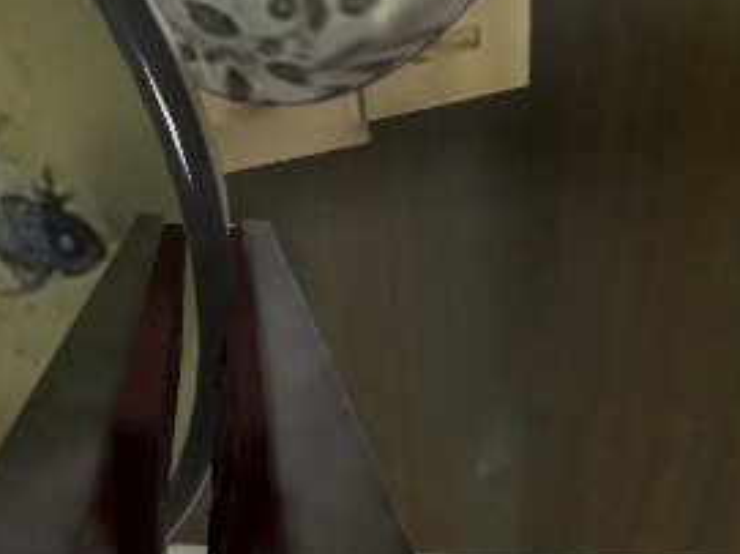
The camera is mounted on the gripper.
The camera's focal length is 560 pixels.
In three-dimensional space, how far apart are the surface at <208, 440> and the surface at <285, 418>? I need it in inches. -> About 1.0 in
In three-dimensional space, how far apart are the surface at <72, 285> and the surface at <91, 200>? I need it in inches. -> About 0.7 in
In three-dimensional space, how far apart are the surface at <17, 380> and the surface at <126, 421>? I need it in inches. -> About 3.4 in
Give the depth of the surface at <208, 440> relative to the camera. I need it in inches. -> About 2.2 in
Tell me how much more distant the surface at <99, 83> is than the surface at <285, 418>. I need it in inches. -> About 1.8 in
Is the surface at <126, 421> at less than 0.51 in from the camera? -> No
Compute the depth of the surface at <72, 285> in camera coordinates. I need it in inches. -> About 3.7 in
